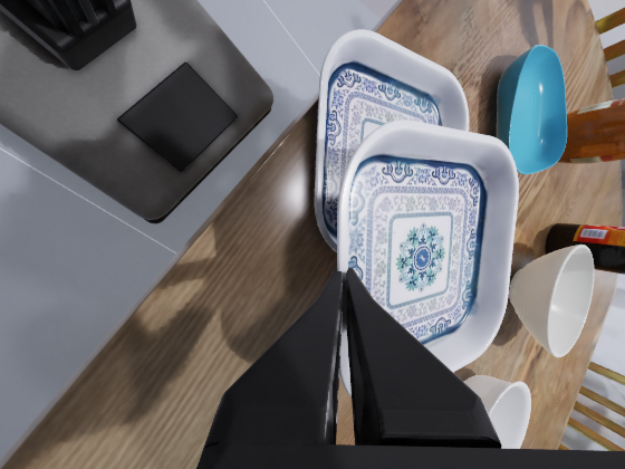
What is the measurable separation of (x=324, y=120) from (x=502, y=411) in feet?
1.341

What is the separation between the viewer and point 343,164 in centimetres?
18.5

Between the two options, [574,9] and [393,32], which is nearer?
[393,32]

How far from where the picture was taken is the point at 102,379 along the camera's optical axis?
0.144 m

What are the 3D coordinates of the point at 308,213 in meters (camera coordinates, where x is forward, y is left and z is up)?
(0.184, 0.001, 0.015)

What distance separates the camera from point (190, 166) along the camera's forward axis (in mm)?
635

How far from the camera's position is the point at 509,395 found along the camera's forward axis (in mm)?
297

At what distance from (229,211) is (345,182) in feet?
0.282

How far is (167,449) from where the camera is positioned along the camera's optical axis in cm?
16.2

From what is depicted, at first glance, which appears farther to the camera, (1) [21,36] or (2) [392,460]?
(1) [21,36]

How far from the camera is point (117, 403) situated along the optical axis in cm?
14.8

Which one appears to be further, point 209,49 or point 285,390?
point 209,49

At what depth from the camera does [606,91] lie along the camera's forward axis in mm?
410

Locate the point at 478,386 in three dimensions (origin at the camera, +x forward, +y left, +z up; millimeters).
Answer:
(274, -191, -173)

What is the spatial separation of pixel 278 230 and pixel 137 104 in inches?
23.25

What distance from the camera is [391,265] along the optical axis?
0.146 meters

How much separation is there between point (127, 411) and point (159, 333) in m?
0.045
